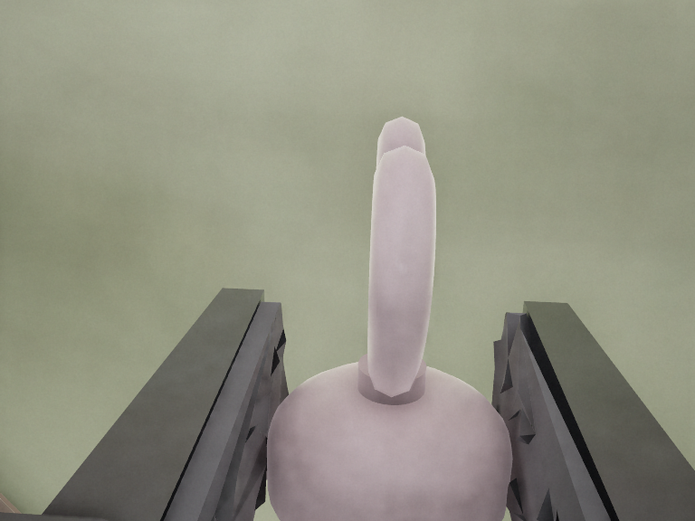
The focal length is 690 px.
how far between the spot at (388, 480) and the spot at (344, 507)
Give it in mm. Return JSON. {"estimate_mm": 4}
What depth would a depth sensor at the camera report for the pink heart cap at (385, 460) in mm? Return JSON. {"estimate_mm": 54}
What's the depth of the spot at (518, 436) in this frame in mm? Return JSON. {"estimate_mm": 56}
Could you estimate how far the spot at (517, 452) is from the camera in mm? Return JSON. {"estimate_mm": 61}
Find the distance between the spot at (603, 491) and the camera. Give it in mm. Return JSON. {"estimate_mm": 44}
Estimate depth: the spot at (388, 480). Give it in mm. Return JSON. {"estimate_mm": 53}
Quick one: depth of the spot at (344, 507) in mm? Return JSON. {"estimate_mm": 53}
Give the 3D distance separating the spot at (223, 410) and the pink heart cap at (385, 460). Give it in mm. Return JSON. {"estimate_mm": 13}
